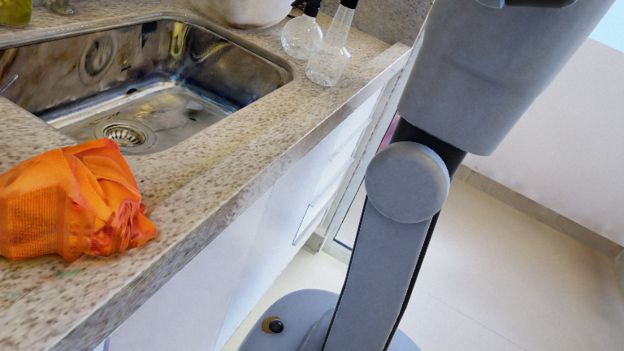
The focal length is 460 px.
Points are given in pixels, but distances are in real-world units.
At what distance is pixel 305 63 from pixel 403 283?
0.531 meters

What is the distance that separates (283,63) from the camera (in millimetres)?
1038

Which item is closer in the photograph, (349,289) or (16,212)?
(16,212)

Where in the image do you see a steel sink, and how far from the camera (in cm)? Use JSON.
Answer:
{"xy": [95, 61], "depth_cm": 91.0}

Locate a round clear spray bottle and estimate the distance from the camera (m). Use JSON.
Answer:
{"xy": [296, 41], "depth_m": 1.024}

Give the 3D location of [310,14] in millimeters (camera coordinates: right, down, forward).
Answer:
(-3, -357, 1020)

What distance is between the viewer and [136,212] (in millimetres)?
452

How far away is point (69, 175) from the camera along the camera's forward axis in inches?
15.56

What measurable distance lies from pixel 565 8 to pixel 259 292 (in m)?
1.026

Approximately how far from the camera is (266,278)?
1.302 m

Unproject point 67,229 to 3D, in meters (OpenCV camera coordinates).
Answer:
(-0.216, 0.048, 0.408)

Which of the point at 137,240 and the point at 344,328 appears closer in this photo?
the point at 137,240

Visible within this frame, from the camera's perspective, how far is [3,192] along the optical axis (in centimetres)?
37.6

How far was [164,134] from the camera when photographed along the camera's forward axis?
0.982 metres

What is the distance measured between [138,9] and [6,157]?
1.915 feet

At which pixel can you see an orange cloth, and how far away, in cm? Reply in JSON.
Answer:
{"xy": [84, 196], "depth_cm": 39.4}

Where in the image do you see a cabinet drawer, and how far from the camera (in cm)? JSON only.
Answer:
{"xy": [326, 197], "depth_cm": 155.4}

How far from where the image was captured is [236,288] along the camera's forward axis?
101.2 centimetres

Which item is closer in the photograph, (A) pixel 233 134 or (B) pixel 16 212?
(B) pixel 16 212

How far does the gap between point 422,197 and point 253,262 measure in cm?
44.4

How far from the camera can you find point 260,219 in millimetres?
879
